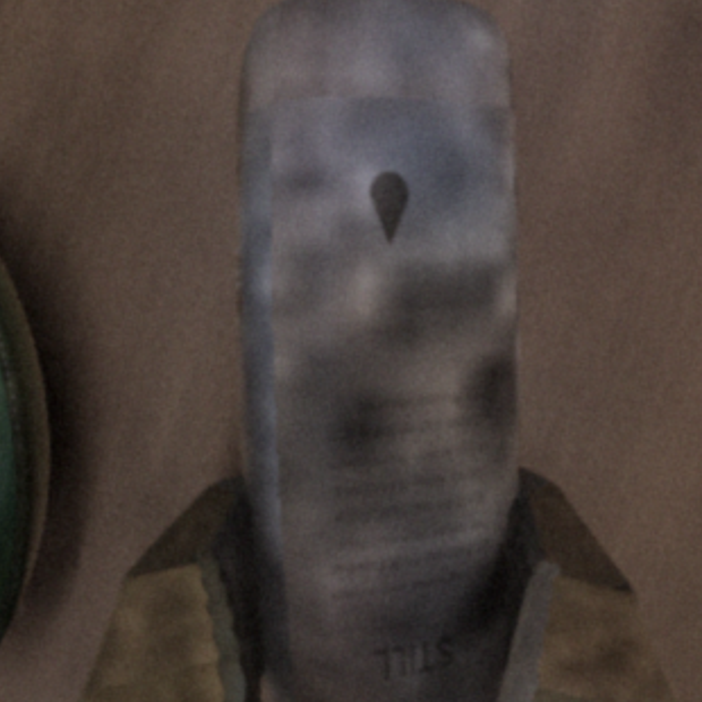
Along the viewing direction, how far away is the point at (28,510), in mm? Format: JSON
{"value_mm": 169}

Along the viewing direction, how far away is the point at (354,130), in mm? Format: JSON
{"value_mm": 117}

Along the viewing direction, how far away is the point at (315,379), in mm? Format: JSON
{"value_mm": 120}

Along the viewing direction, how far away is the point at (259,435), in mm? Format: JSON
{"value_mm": 127}

